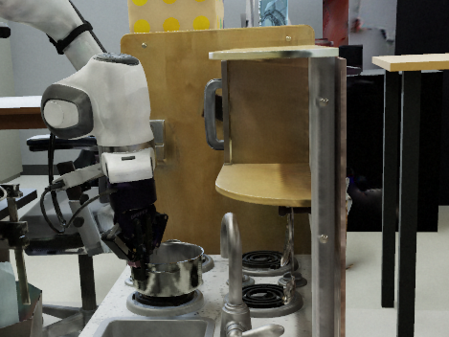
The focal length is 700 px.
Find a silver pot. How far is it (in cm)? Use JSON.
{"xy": [169, 264], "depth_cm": 111.9}
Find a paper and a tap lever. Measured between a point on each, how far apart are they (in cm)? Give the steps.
Paper: at (8, 287), depth ≈ 193.0 cm
Tap lever: at (252, 335), depth ≈ 93.7 cm
Offset in the image plane ≈ 57.5 cm
Depth offset = 193.0 - 93.7 = 99.3 cm
Distance = √(offset in the image plane² + depth offset²) = √(57.5² + 99.3²) = 114.7 cm
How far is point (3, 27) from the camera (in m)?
1.567
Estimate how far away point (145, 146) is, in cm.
104.9
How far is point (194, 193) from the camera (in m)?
1.451
